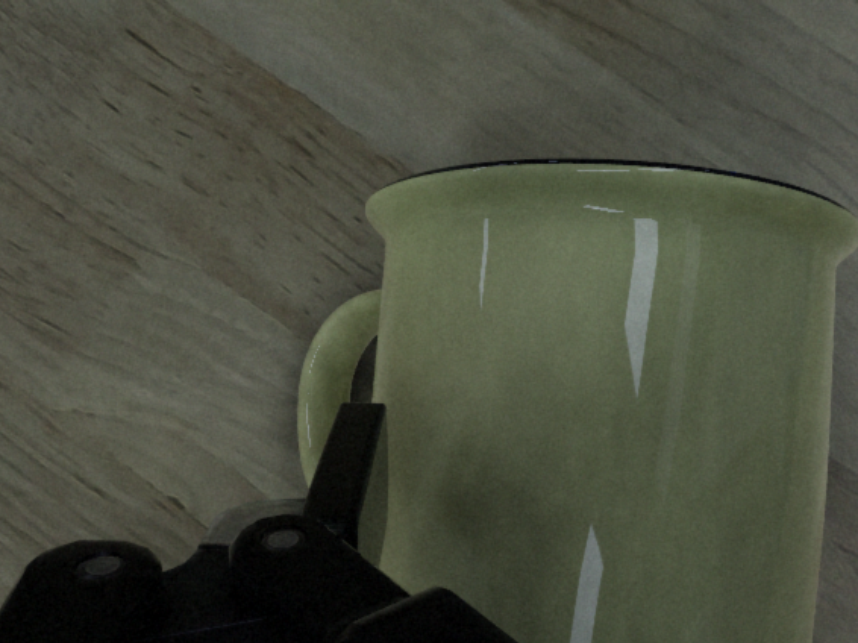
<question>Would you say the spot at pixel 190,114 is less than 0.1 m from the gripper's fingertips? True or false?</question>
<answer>false</answer>
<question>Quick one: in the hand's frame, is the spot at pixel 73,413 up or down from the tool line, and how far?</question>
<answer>down 0.030 m</answer>
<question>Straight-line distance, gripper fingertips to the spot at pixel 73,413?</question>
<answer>approx. 0.154 m</answer>
